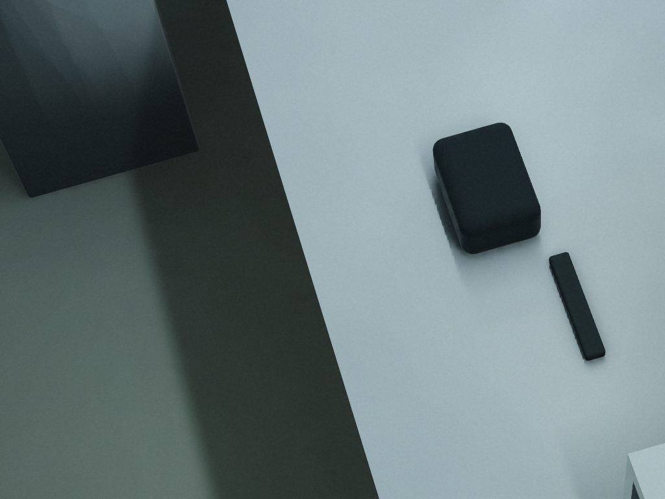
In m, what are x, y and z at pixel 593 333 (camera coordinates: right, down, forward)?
(0.303, 0.098, 2.168)

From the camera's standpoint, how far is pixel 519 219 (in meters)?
2.194

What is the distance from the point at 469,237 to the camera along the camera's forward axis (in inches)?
86.54

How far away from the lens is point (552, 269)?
2219 mm

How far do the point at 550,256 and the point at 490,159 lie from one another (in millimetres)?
136

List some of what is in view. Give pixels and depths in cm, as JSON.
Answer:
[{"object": "black rounded case", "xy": [482, 167], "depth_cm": 222.3}]

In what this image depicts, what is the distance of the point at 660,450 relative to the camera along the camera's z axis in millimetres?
1896

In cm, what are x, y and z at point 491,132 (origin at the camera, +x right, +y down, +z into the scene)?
(19.1, -14.0, 224.4)

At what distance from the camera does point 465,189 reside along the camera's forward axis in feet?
7.254

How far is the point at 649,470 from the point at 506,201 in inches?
17.07

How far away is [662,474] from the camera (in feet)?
6.181

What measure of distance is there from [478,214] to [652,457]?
1.381 ft

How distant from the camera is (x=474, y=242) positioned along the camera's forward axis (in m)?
2.210

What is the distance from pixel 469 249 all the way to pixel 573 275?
0.127 m

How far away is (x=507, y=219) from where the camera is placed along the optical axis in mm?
2191
